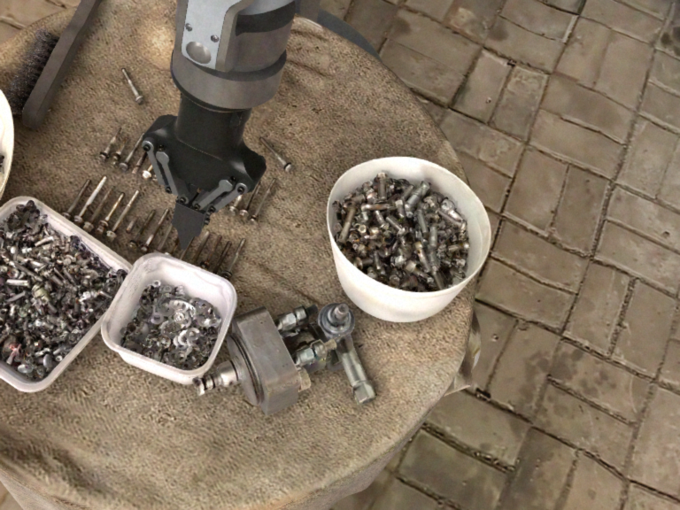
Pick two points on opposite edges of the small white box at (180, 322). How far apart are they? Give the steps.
Actual size ≈ 10.2 cm
Opposite edges: (116, 295), (223, 340)
Apparent size = √((223 − 116)² + (340 − 295)²) = 116 px
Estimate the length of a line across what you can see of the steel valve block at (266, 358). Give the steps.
Actual size ≈ 12.7 cm
Opposite edges: (197, 393), (323, 330)
Apparent size = √((323 − 197)² + (393 − 330)²) = 141 px
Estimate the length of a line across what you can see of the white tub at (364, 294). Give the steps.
Actual size ≈ 15.8 cm
Opposite edges: (394, 156), (428, 317)
Apparent size = √((428 − 394)² + (317 − 156)²) = 165 px
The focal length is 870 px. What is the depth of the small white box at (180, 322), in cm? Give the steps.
Depth = focal length × actual size / apparent size = 870 × 10.2 / 116 = 76.5 cm
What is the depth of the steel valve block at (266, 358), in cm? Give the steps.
Depth = focal length × actual size / apparent size = 870 × 12.7 / 141 = 78.4 cm
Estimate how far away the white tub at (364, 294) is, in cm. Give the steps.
Depth = focal length × actual size / apparent size = 870 × 15.8 / 165 = 83.3 cm
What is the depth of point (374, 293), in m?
0.799
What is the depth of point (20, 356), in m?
0.752
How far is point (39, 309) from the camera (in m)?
0.779
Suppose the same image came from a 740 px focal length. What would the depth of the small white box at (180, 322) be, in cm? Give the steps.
Depth = focal length × actual size / apparent size = 740 × 10.2 / 116 = 65.1 cm
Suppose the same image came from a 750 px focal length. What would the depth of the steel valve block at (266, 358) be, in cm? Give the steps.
Depth = focal length × actual size / apparent size = 750 × 12.7 / 141 = 67.6 cm
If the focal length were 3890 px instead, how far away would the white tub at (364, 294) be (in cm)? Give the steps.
Depth = focal length × actual size / apparent size = 3890 × 15.8 / 165 = 372.5 cm
